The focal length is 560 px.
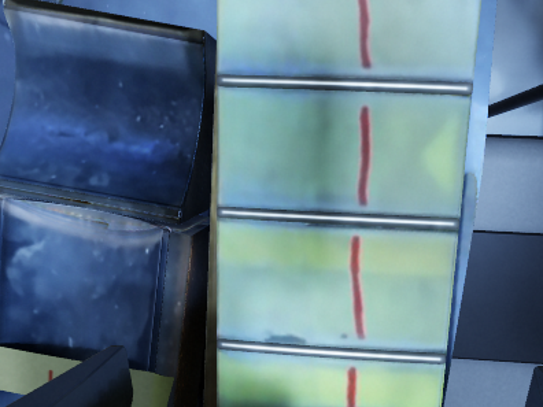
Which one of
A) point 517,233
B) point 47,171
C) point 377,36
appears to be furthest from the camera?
point 517,233

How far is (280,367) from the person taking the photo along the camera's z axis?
0.374 ft

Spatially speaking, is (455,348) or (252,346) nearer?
(252,346)

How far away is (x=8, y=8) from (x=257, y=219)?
4.42 inches

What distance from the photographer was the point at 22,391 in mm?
182

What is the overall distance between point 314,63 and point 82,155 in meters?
0.098

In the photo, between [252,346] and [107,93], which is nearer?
[252,346]

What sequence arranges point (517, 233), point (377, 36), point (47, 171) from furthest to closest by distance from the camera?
1. point (517, 233)
2. point (47, 171)
3. point (377, 36)

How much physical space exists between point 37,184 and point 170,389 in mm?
75

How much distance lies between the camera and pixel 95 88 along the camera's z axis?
0.177 meters

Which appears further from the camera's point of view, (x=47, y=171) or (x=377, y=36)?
(x=47, y=171)

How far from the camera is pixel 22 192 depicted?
175mm

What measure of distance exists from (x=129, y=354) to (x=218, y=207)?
97 mm

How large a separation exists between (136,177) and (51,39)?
0.049 metres

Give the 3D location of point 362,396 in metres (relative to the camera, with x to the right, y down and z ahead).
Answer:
(0.019, 0.039, 0.113)

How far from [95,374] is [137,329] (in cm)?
8.6

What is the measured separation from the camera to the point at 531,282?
813 mm

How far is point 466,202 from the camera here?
0.200 meters

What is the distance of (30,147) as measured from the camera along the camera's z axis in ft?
0.584

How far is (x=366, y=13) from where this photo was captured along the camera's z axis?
103 millimetres

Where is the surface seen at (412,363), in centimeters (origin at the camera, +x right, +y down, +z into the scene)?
(2.8, 3.2, 11.1)

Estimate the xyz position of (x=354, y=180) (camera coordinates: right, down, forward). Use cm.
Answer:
(1.6, -0.4, 10.7)

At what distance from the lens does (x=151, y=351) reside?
0.582ft
